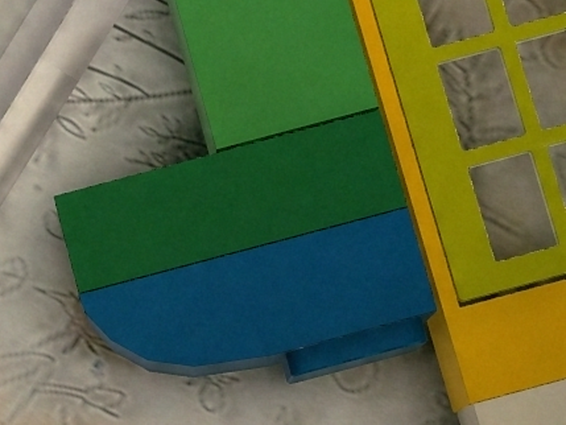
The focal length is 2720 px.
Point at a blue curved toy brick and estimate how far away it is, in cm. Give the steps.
Location: (305, 313)
Endpoints: (120, 356), (427, 275)
Span in the image = √((427 − 120)² + (356 − 275)²) = 318 px
True span ≈ 6.0 cm
Distance from the camera = focal length × true span ÷ span in the image = 2720 × 6.0 ÷ 318 = 51.3 cm
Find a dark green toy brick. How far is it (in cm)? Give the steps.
Location: (106, 240)
Endpoints: (65, 245), (393, 158)
Span in the image = √((393 − 65)² + (245 − 158)²) = 339 px
True span ≈ 6.4 cm
Distance from the camera = focal length × true span ÷ span in the image = 2720 × 6.4 ÷ 339 = 51.4 cm
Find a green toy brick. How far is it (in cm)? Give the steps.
Location: (246, 50)
Endpoints: (183, 58), (352, 12)
Span in the image = √((352 − 183)² + (58 − 12)²) = 175 px
True span ≈ 3.3 cm
Distance from the camera = focal length × true span ÷ span in the image = 2720 × 3.3 ÷ 175 = 51.3 cm
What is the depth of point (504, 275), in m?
0.51
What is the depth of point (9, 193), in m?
0.55
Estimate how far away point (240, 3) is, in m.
0.52
